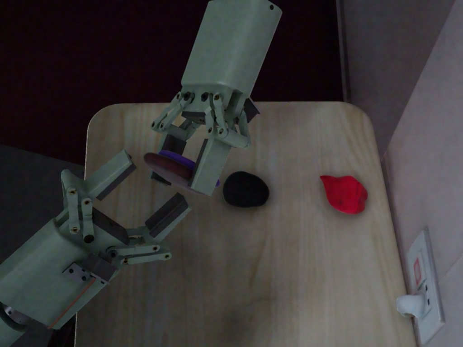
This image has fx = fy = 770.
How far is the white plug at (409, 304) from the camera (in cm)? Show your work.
Real span ~ 3.5 cm
Edges: (396, 304), (424, 304)
Span in pixels = 424 - 396 = 28 px
Distance = focal length * real span / span in pixels = 770 * 3.5 / 28 = 96.2 cm
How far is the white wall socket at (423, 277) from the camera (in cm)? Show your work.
Real span ~ 12.3 cm
Edges: (416, 237), (434, 336)
Span in pixels = sqrt((434 - 416)**2 + (336 - 237)**2) = 101 px
Distance = focal length * real span / span in pixels = 770 * 12.3 / 101 = 93.8 cm
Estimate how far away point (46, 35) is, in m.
2.06
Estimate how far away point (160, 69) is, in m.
2.01
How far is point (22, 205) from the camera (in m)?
1.39
